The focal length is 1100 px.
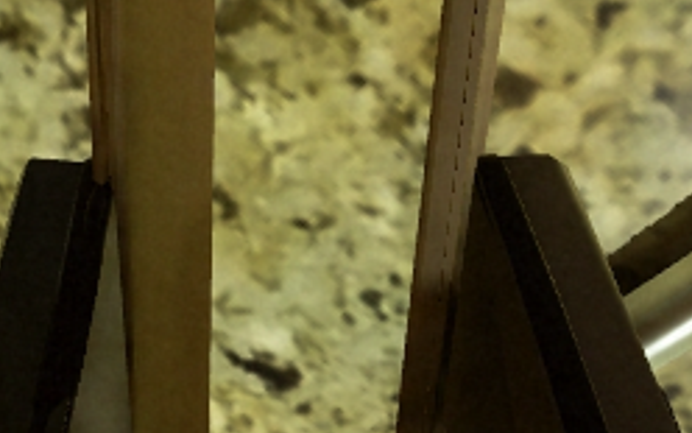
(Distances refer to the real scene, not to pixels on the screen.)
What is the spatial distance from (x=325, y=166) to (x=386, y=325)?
0.157 feet

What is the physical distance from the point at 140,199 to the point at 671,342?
0.200 meters

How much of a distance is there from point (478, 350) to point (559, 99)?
0.604ft

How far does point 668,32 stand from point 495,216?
182 millimetres

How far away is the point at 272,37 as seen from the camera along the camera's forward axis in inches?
10.11

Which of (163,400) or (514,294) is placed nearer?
(514,294)

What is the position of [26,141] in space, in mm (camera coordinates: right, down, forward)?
(-86, -20, 288)

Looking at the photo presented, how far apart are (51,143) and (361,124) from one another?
85 mm

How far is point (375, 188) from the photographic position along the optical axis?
10.67 inches

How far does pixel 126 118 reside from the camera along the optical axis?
67 millimetres

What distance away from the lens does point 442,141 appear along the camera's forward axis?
0.206ft

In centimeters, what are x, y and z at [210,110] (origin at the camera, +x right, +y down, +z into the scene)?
(-1.1, -0.8, 8.5)

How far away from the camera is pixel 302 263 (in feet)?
0.942

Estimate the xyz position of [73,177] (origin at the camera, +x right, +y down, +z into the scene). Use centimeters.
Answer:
(-1.8, -0.3, 7.0)

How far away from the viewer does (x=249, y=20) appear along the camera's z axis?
0.840 ft

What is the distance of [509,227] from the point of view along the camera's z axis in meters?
0.068

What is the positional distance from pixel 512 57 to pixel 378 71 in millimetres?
30

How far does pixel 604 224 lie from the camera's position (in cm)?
26.2

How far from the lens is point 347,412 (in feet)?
1.013
